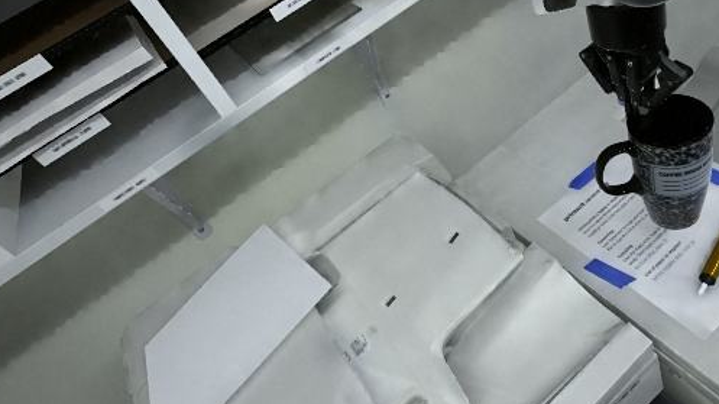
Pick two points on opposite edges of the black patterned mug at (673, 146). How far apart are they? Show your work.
True size ≈ 13.0 cm
Endpoints: (641, 198), (702, 101)
Size in pixels = √((702 − 641)² + (198 − 101)²) = 115 px
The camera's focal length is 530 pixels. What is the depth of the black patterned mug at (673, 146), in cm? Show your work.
Distance = focal length × true size ÷ size in pixels = 530 × 13.0 ÷ 115 = 59.9 cm
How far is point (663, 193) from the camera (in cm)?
60.6
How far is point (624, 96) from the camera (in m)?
0.599
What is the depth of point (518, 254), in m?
0.624
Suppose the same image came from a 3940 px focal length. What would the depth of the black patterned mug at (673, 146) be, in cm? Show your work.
Distance = focal length × true size ÷ size in pixels = 3940 × 13.0 ÷ 115 = 445.4 cm
